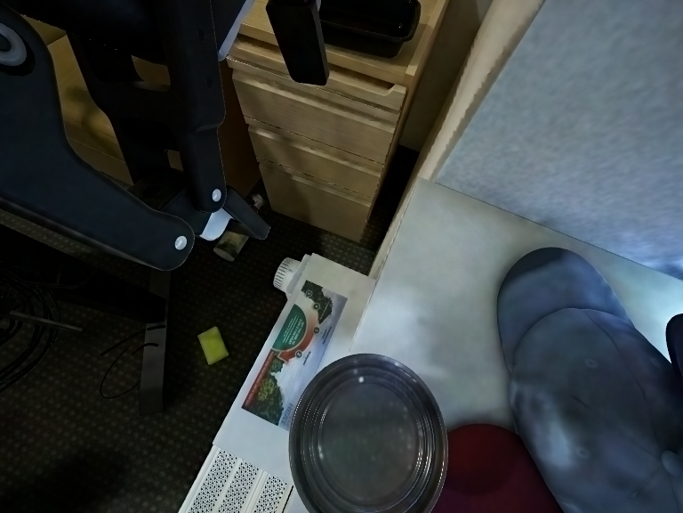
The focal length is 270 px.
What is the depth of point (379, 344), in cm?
25.1
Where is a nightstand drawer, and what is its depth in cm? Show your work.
Location: (285, 106)
Edges: (234, 86), (392, 137)
Apparent span = √((392 − 234)² + (137 − 86)²) = 166 px
True span ≈ 38.4 cm
Depth = focal length × true span ÷ apparent span = 270 × 38.4 ÷ 166 = 62.5 cm
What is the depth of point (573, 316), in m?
0.241
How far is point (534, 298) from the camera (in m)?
0.261
